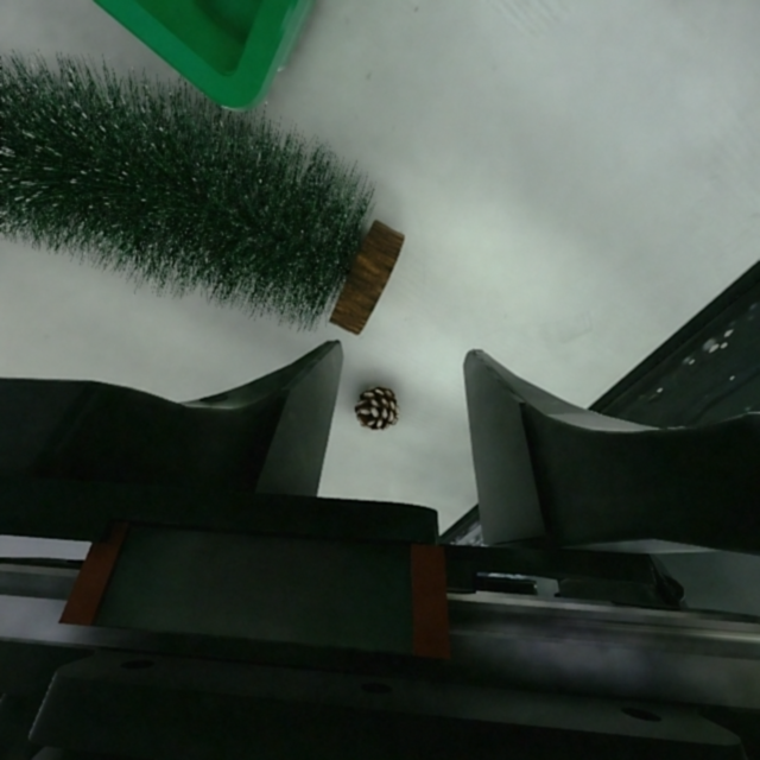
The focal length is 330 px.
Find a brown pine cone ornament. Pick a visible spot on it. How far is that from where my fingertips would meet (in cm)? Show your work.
Where the fingertips would meet: pixel (400, 338), depth: about 14.1 cm
Brown pine cone ornament: pixel (378, 401), depth: about 28.8 cm
Forward = object depth - fingertip depth = 28.8 - 14.1 = 14.7 cm
Right of the fingertips: about -1.0 cm
Down from the fingertips: about 3.7 cm
Straight-line distance = sqrt(forward^2 + right^2 + down^2) = sqrt(14.7^2 + (-1.0)^2 + 3.7^2) = 15.2 cm
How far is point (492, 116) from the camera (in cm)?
19.8
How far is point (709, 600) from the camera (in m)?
0.483
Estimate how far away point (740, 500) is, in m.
0.033
